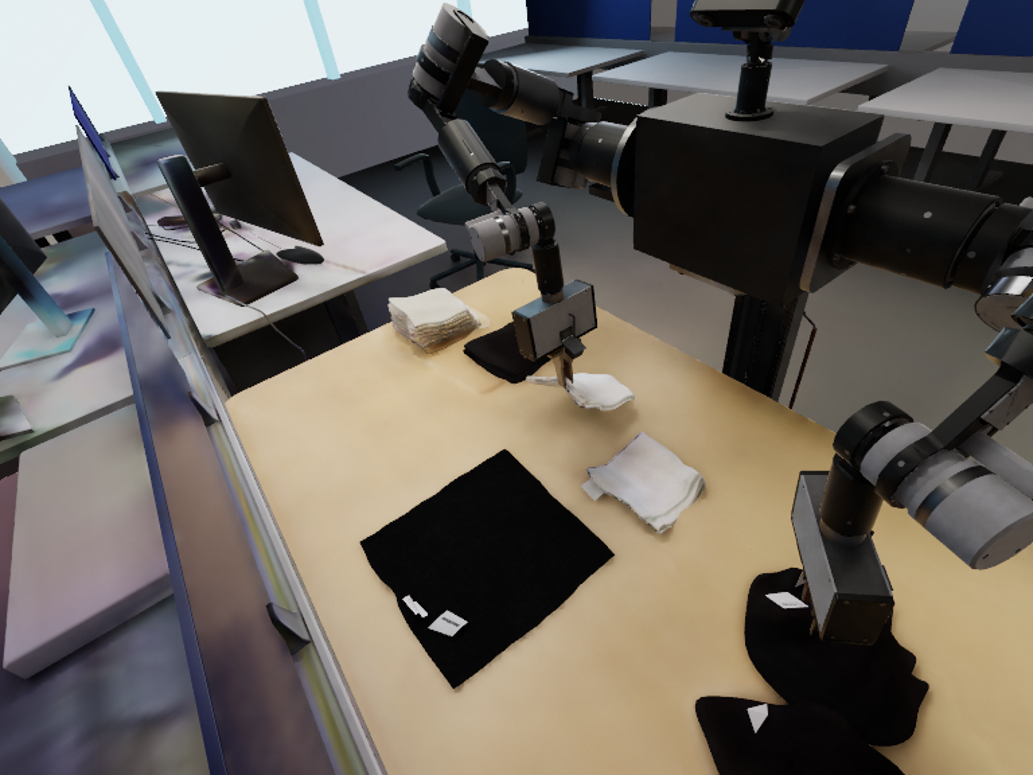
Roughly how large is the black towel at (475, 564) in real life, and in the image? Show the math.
Physical size ≈ 30.8 cm
Edge pixels: (403, 618), (559, 503)
Apparent size = √((559 − 403)² + (618 − 503)²) = 194 px
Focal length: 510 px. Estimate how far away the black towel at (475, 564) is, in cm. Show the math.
Distance = focal length × physical size ÷ apparent size = 510 × 30.8 ÷ 194 = 81.0 cm
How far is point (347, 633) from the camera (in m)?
0.770
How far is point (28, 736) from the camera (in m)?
0.673
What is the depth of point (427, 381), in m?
1.201
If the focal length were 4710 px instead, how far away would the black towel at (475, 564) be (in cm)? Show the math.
Distance = focal length × physical size ÷ apparent size = 4710 × 30.8 ÷ 194 = 747.8 cm
